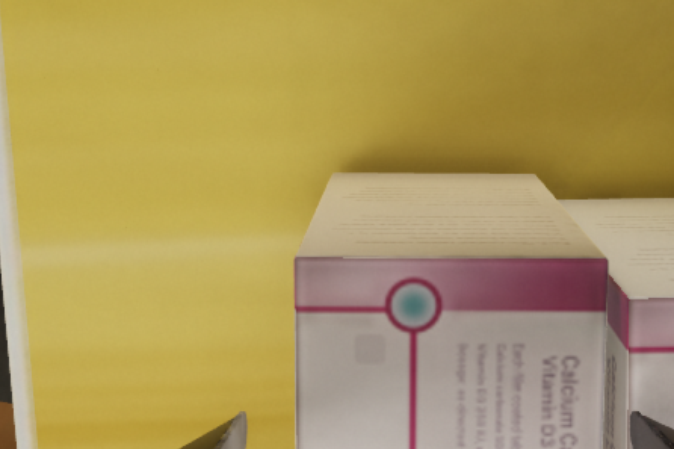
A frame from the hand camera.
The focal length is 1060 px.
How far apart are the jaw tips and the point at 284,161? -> 109 millimeters.
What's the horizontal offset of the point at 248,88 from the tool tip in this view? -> Left: 43 millimeters.
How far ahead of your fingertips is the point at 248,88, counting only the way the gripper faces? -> 102 millimeters.
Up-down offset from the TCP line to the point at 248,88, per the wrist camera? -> Up: 41 millimeters.
